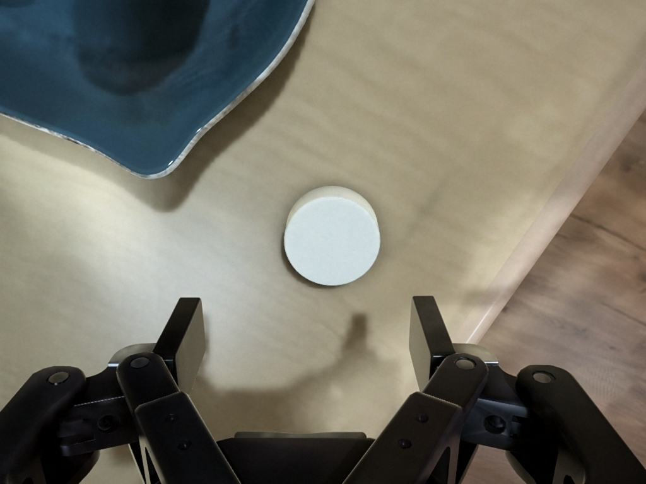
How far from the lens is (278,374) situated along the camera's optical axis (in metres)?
0.293

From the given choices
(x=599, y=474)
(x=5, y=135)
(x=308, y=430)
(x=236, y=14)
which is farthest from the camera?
(x=308, y=430)

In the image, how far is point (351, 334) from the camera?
0.283 metres

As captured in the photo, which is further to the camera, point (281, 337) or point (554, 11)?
point (281, 337)

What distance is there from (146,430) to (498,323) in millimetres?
1124

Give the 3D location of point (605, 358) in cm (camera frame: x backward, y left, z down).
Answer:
(-117.9, -61.4, 25.2)

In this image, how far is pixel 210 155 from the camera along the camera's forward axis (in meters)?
0.250

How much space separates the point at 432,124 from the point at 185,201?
4.73 inches

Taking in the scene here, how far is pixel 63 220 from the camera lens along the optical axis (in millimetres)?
263

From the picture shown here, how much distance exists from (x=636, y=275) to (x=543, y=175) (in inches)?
39.95

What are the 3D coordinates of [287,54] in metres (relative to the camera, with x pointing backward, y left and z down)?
(-0.234, 0.015, -0.081)

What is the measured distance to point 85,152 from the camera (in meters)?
0.250

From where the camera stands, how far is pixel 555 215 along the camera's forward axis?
0.848 feet

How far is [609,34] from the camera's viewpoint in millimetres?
229

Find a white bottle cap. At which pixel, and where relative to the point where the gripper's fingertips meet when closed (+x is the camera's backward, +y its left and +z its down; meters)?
(332, 229), offset (-0.048, -0.010, -0.031)

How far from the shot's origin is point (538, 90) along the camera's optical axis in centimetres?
23.7

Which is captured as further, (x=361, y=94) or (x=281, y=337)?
(x=281, y=337)

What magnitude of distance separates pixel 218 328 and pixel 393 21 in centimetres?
17.0
